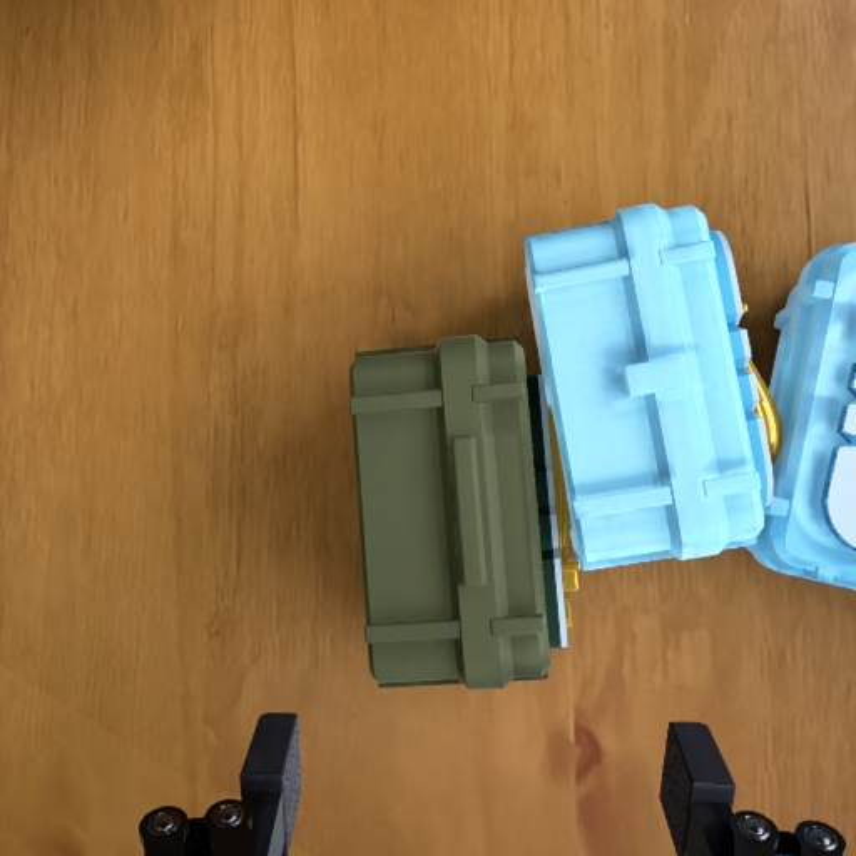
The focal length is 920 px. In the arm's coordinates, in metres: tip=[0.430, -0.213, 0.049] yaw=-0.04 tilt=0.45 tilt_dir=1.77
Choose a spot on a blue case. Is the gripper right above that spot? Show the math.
Blue case: at (661, 490)
Spot straight below the gripper: (497, 686)
Gap right in the picture ≈ 0.042 m
Gap up in the picture ≈ 0.052 m
Picture right, in the arm's axes = (cos(yaw), sin(yaw)) = (cos(-0.04), sin(-0.04)) = (0.999, -0.040)
Picture up, in the arm's axes = (-sin(yaw), cos(yaw)) = (0.040, 0.999)
Move = gap right * picture right + gap up * picture up = 0.042 * (0.999, -0.040) + 0.052 * (0.040, 0.999) = (0.044, 0.050) m
New position = tip + move = (0.430, -0.213) + (0.044, 0.050) = (0.474, -0.163) m
Length of the move = sqrt(0.044^2 + 0.050^2) = 0.067 m
Lined up (within 0.02 m)? 0.067 >= 0.02, so no
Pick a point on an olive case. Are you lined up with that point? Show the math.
Olive case: at (440, 433)
Spot straight below the gripper: (497, 686)
Gap right in the picture ≈ -0.017 m
Gap up in the picture ≈ 0.066 m
Picture right, in the arm's axes = (cos(yaw), sin(yaw)) = (cos(-0.04), sin(-0.04)) = (0.999, -0.040)
Picture up, in the arm's axes = (-sin(yaw), cos(yaw)) = (0.040, 0.999)
Move = gap right * picture right + gap up * picture up = -0.017 * (0.999, -0.040) + 0.066 * (0.040, 0.999) = (-0.014, 0.067) m
New position = tip + move = (0.430, -0.213) + (-0.014, 0.067) = (0.416, -0.146) m
Length of the move = sqrt((-0.014)^2 + 0.067^2) = 0.068 m
Lined up (within 0.02 m)? 0.068 >= 0.02, so no
